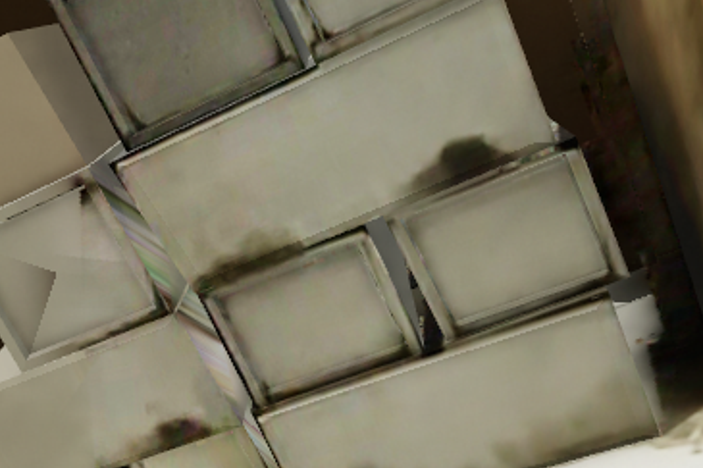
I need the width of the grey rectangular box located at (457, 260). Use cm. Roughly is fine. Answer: 11 centimeters.
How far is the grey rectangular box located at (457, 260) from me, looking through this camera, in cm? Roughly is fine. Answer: 46 centimeters.
